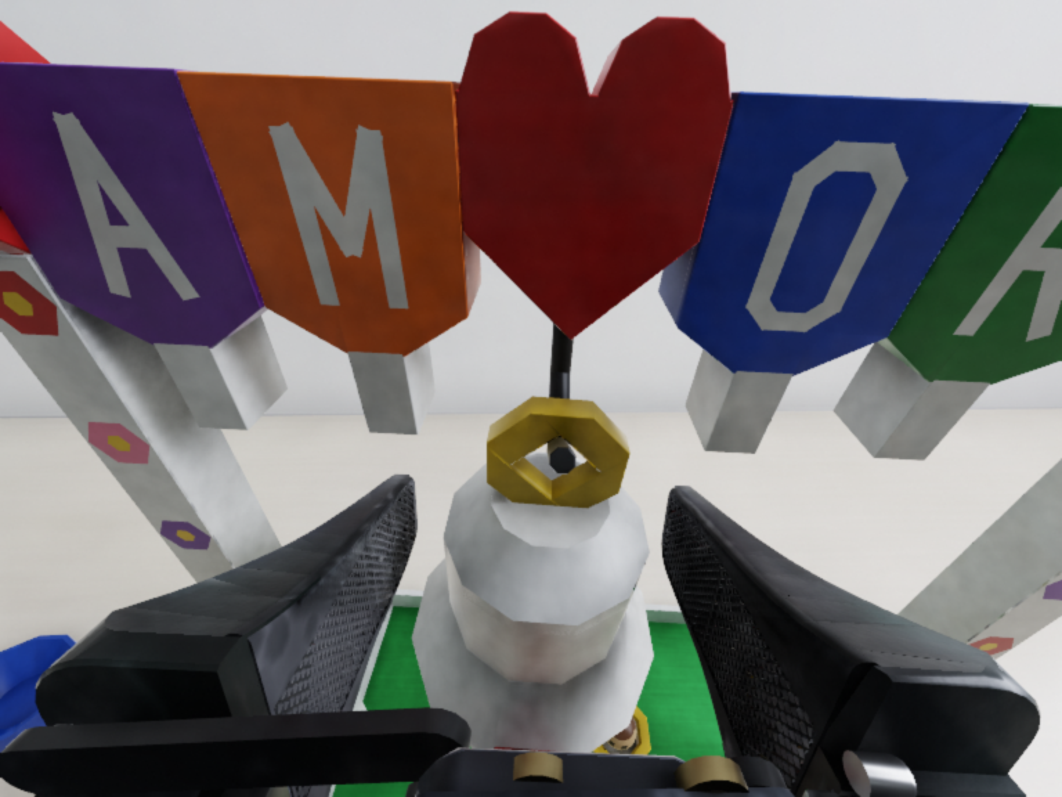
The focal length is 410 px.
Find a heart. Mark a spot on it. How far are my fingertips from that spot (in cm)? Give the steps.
Where the fingertips would meet: at (540, 506), depth: about 12.3 cm
Heart: at (566, 205), depth: about 5.5 cm
Forward = object depth - fingertip depth = 5.5 - 12.3 = -6.8 cm
Right of the fingertips: about 0.2 cm
Down from the fingertips: about -5.8 cm
Distance = sqrt(forward^2 + right^2 + down^2) = sqrt((-6.8)^2 + 0.2^2 + (-5.8)^2) = 8.9 cm
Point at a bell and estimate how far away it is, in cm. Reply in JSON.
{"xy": [513, 594], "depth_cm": 8.6}
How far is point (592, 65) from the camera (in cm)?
29.9
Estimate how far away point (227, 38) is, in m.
0.280
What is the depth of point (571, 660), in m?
0.096
